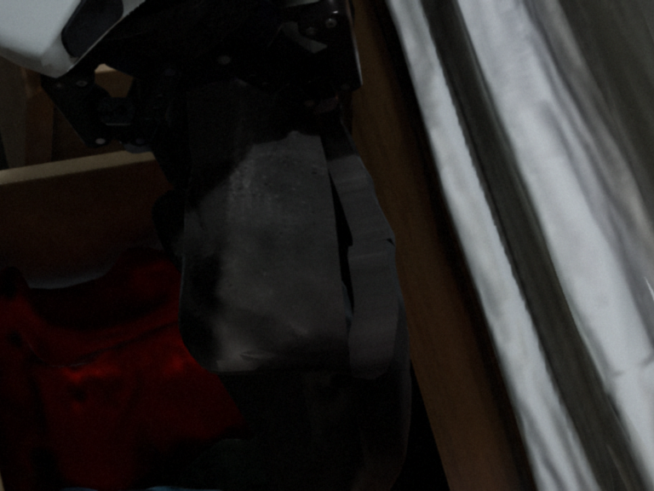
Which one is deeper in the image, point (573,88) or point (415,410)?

point (415,410)

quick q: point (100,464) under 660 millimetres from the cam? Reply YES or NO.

NO

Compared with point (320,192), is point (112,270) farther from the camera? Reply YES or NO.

YES

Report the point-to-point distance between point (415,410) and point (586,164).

approximately 419 millimetres

